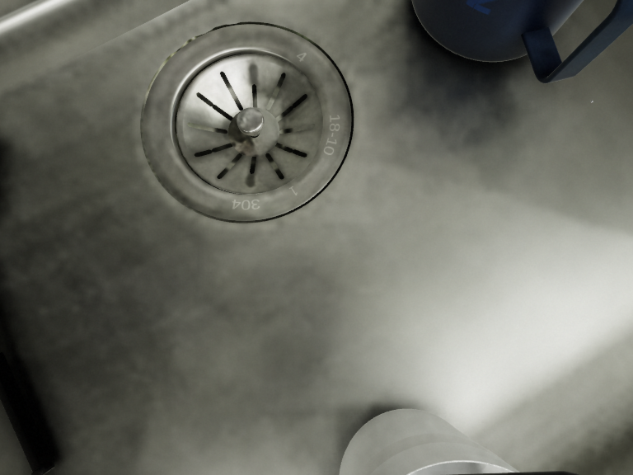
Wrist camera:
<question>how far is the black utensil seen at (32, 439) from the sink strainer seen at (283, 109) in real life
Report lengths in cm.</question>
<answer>21.0 centimeters</answer>
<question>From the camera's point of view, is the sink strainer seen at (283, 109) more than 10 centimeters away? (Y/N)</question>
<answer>Y</answer>
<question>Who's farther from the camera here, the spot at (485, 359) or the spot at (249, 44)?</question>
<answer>The spot at (249, 44)</answer>
